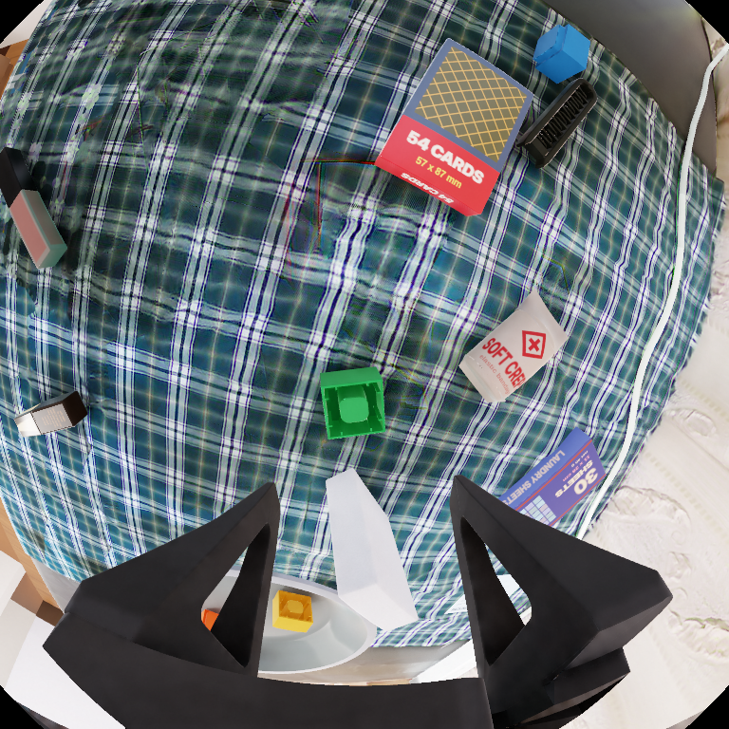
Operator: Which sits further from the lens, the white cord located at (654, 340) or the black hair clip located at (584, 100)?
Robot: the white cord
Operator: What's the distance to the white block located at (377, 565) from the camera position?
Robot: 0.142 metres
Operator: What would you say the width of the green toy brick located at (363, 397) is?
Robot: 0.031 metres
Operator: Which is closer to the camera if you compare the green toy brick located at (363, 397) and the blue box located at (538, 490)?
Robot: the green toy brick
